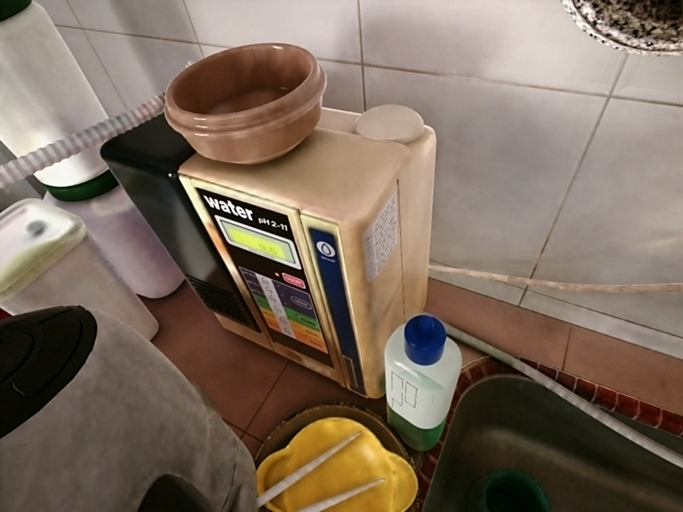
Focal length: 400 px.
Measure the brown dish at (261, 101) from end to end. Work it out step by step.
Actual size ~ 9.7 cm
Endpoints: (165, 117), (323, 93)
Apparent size = sqrt((323 - 165)**2 + (117 - 93)**2) = 160 px
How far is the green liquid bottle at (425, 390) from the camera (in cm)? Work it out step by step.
Actual size ~ 5.6 cm
Endpoints: (385, 378), (452, 398)
Apparent size = sqrt((452 - 385)**2 + (398 - 378)**2) = 70 px
Distance = focal length * actual size / apparent size = 400 * 5.6 / 70 = 32.0 cm
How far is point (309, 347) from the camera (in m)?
0.399
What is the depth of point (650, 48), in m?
0.242
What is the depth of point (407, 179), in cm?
26.6
